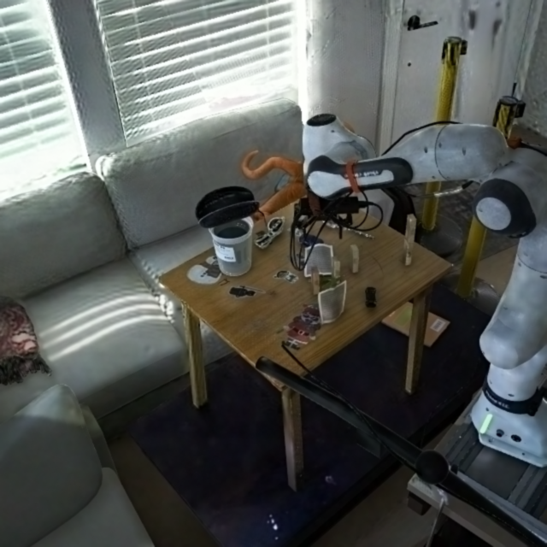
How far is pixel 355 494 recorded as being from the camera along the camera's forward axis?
6.643 ft

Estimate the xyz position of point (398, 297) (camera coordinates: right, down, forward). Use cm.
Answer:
(31.7, 6.0, 171.3)

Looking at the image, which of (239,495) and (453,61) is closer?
(239,495)

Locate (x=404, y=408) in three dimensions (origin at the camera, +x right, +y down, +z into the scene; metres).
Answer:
(0.409, 0.420, 2.107)

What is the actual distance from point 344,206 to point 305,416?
0.799 m

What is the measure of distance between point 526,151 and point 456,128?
138 millimetres

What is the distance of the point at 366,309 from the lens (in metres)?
1.684

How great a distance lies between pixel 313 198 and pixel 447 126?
381 mm

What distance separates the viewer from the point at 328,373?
87.46 inches

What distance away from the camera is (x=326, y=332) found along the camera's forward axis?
163.3cm

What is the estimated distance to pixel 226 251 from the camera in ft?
5.680

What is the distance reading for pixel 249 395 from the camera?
2171 millimetres

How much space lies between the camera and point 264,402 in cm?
214.8

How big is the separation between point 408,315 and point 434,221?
1003 mm

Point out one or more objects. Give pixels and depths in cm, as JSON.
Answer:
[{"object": "food pouch", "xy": [330, 302], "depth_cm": 161.8}, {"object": "black case", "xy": [220, 203], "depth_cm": 176.9}, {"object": "plastic bucket", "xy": [237, 248], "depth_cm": 172.4}, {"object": "sunglasses", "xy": [263, 241], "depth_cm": 187.9}]

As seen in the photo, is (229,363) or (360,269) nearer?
(360,269)

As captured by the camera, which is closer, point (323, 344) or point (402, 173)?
point (402, 173)

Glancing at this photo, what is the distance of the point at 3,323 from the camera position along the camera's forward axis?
2.395 m
